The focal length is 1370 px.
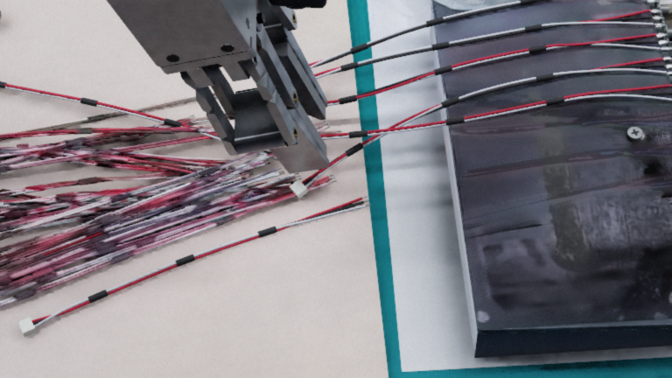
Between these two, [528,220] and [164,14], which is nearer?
[164,14]

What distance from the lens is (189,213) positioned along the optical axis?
67.4 centimetres

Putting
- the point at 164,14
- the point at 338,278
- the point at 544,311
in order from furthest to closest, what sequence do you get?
1. the point at 338,278
2. the point at 544,311
3. the point at 164,14

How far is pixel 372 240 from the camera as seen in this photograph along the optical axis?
67.0 cm

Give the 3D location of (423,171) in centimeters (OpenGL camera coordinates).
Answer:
(4.5, 0.9, -69.8)

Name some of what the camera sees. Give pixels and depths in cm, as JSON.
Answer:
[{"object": "potentiometer", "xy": [666, 51], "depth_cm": 70.5}, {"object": "white sheet", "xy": [416, 188], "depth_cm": 69.1}, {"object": "loose wire harness", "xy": [148, 222], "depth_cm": 67.0}]

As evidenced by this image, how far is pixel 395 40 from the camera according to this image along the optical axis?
753 millimetres

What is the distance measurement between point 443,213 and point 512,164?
4.4 cm

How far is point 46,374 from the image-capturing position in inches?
24.73

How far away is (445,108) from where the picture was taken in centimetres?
68.7

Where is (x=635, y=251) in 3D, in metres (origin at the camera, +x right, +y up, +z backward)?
(0.138, -0.029, -0.631)

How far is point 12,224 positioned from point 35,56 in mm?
119

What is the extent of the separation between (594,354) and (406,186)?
0.129m

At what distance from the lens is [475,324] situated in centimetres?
61.8

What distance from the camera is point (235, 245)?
2.194 feet

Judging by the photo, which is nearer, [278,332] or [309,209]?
[278,332]

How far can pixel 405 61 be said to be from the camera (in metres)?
0.744

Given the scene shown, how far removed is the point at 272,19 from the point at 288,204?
0.340ft
